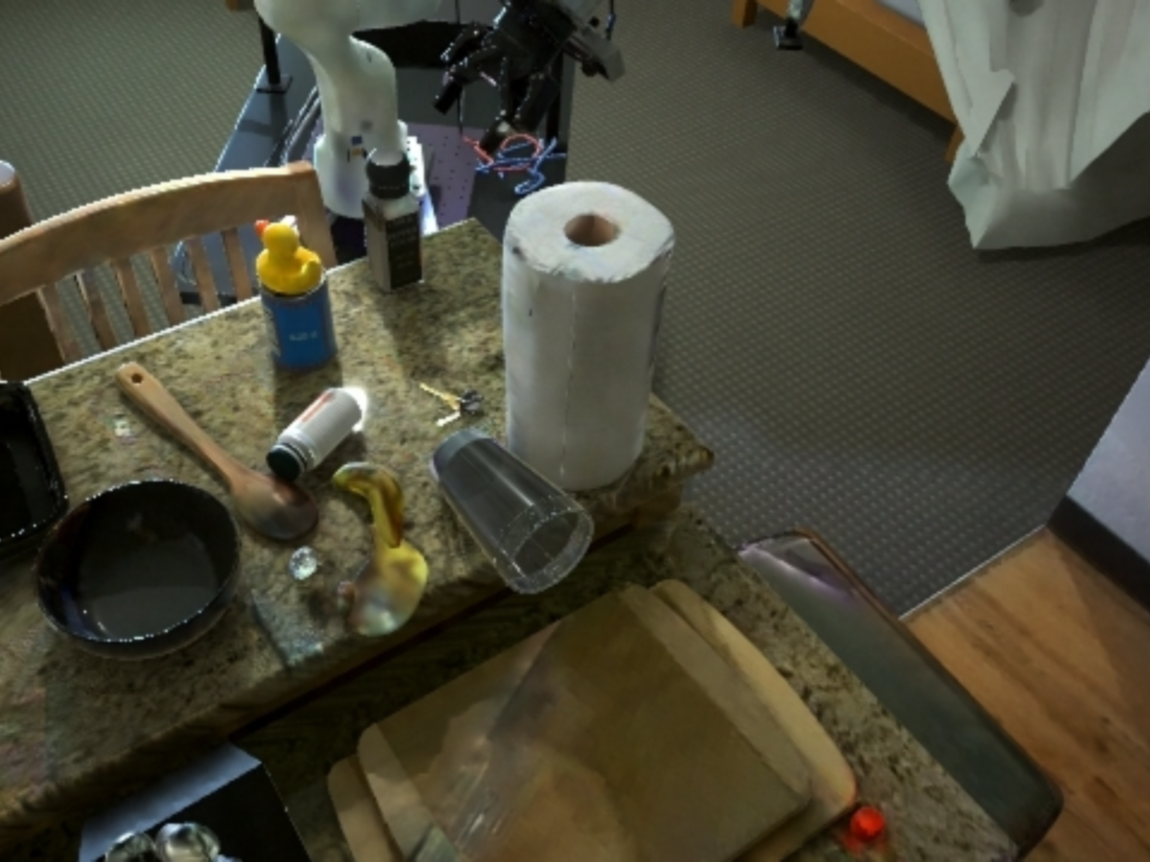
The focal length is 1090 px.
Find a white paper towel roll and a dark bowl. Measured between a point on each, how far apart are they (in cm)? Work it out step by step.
White paper towel roll: at (590, 408), depth ≈ 104.4 cm
Dark bowl: at (164, 556), depth ≈ 105.5 cm
Offset across the image ≈ 43.5 cm
Depth offset = 105.5 − 104.4 = 1.1 cm
Total distance = √(offset across the image² + depth offset²) = √(43.5² + 1.1²) = 43.5 cm
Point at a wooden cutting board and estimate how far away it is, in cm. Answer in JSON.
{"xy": [818, 762], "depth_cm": 104.7}
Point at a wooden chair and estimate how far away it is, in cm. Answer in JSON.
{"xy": [152, 207], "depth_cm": 133.3}
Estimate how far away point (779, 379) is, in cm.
262.4
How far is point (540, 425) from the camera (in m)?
1.073
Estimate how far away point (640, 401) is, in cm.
107.9
